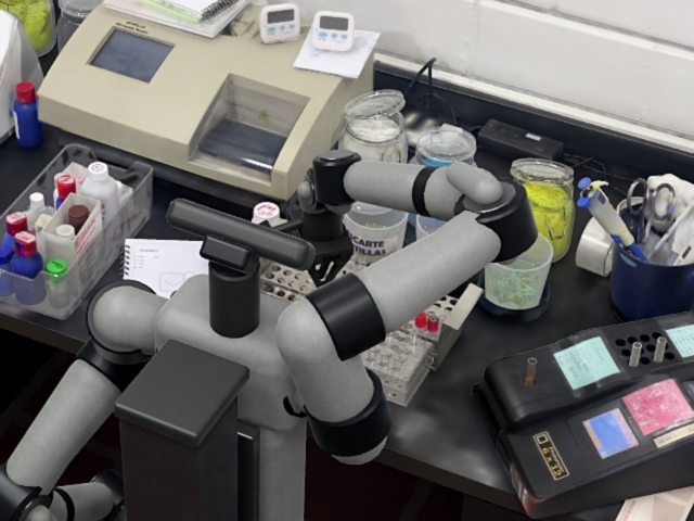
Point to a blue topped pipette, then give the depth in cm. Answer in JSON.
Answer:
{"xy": [594, 202], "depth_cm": 234.8}

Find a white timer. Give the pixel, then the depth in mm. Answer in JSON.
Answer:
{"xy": [334, 24], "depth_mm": 2632}

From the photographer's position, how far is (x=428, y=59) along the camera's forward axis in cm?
282.8

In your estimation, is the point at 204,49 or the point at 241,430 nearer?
the point at 241,430

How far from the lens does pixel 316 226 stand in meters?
2.271

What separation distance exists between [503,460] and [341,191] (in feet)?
1.393

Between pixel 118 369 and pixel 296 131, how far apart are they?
57.2 centimetres

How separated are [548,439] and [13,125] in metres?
1.072

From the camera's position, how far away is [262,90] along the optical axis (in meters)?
2.604

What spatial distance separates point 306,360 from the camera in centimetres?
185.0

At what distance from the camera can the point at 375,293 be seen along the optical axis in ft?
6.096

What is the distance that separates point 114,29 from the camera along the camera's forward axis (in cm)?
269.6

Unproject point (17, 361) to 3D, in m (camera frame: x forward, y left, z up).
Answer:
(3.531, 0.697, -0.215)

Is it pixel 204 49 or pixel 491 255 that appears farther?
pixel 204 49

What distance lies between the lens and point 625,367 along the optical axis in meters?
2.251

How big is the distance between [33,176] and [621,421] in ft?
3.448

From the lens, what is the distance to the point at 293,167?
2518mm

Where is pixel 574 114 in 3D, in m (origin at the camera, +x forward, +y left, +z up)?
(2.768, -0.377, 0.242)

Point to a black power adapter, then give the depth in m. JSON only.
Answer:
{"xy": [492, 139], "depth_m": 2.757}
